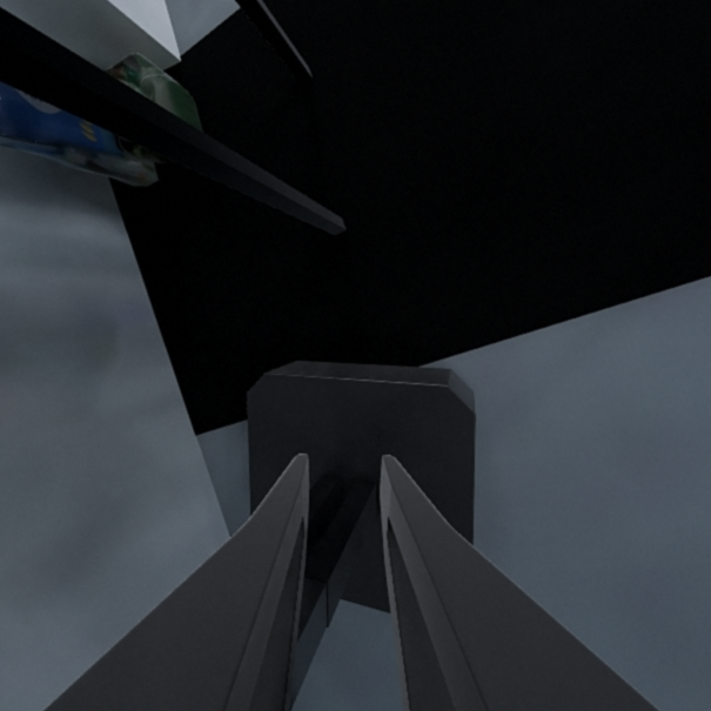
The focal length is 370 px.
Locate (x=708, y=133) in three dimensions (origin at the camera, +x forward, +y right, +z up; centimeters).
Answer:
(86.9, 79.7, 51.3)

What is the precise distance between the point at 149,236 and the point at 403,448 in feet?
3.952

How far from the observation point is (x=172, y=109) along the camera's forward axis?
3.374 feet

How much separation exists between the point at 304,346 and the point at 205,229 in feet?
1.850

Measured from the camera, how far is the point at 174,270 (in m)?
1.331

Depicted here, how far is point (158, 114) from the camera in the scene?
419mm

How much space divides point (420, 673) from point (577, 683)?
4.5 centimetres

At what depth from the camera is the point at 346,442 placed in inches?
38.78

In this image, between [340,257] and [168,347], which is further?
[168,347]

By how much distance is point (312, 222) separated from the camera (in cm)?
94.8

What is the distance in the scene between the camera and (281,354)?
4.130 ft

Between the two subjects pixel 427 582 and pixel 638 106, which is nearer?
pixel 427 582

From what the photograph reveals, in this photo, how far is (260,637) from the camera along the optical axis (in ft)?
0.167

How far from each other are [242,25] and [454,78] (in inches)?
28.91

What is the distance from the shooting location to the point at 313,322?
1.208 metres

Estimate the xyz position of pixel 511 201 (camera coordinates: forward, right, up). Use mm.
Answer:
(996, 413, 419)

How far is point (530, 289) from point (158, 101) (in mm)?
1211

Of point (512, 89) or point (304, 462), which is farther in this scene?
point (512, 89)

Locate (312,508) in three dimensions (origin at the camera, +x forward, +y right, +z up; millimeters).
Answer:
(858, -103, -334)

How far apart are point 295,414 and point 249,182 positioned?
1.986 feet

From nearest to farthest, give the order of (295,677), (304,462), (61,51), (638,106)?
(304,462) → (61,51) → (295,677) → (638,106)

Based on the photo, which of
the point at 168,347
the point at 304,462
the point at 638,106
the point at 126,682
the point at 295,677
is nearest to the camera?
the point at 126,682

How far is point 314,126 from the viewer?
43.44 inches
